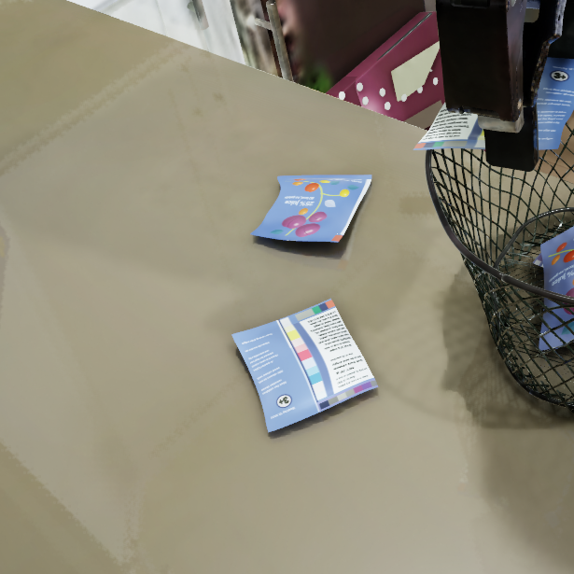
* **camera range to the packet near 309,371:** 53.8 cm
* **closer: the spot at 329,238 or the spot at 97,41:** The spot at 329,238
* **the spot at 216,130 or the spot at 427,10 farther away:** The spot at 427,10
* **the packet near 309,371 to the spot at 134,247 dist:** 18.6 cm
